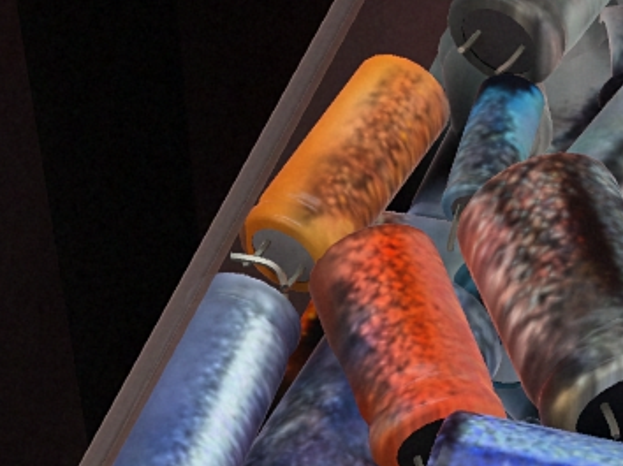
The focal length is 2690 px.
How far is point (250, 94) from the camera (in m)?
0.931
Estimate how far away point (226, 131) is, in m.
0.918
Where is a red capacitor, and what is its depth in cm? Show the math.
Position in the image: (439, 364)
Edge pixels: (346, 376), (468, 325)
Apparent size = sqrt((468 - 346)^2 + (376 - 325)^2) = 132 px
Real size: about 1.3 cm
Distance = focal length * real size / apparent size = 2690 * 1.3 / 132 = 26.5 cm
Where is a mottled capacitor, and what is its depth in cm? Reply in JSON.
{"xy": [579, 283], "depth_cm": 25.2}
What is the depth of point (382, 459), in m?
0.260
